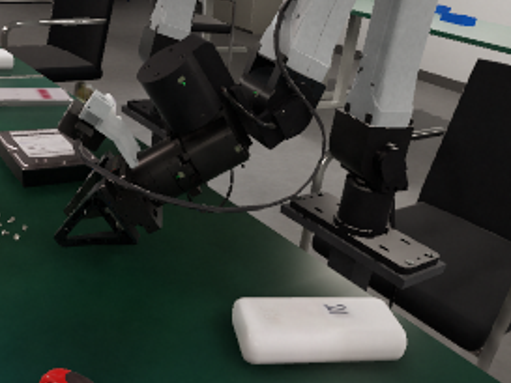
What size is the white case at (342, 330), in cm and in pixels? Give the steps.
Physical span ≈ 14.9 cm
Opposite edges: (233, 330), (404, 330)
Span in the image = 404 − 233 = 171 px
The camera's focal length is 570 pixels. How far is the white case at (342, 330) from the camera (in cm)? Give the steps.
Depth = focal length × physical span / span in the image = 570 × 14.9 / 171 = 49.7 cm
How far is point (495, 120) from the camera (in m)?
1.454
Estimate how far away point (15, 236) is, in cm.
60.5
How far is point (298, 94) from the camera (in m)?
0.530
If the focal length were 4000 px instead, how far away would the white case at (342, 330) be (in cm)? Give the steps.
Depth = focal length × physical span / span in the image = 4000 × 14.9 / 171 = 348.5 cm
